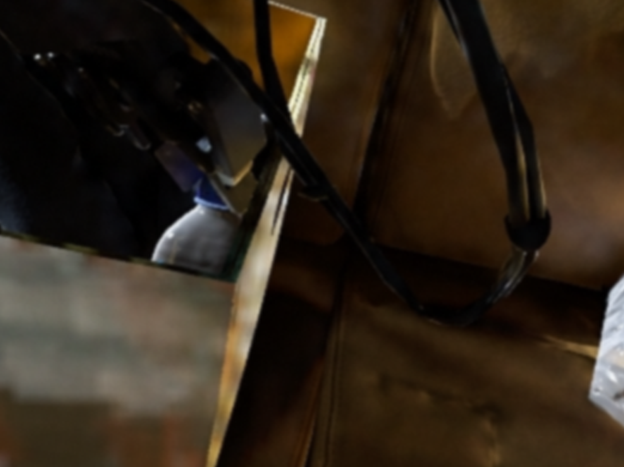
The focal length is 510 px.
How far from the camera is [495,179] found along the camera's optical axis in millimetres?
491

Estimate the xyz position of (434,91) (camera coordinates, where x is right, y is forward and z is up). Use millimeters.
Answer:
(118, 463, 135)

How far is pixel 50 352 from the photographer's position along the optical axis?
23.7 cm

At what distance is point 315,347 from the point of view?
520 mm

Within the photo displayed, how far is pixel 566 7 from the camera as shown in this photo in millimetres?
405

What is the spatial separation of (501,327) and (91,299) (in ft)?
1.46

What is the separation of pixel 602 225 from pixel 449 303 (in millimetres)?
184

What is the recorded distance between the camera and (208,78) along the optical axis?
0.22m

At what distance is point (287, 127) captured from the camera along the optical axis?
0.14 m

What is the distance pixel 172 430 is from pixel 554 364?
0.40m

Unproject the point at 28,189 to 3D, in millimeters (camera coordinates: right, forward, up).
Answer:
(-160, 324, 27)

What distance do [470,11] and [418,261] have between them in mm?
552

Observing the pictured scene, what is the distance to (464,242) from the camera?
546 millimetres

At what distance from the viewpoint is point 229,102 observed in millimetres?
223

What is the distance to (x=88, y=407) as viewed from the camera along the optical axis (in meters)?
0.26

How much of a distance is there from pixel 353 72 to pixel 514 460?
0.38 meters

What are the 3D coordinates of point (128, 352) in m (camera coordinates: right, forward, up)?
(-0.074, 0.231, -0.049)

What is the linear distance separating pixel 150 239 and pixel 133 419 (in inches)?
5.54
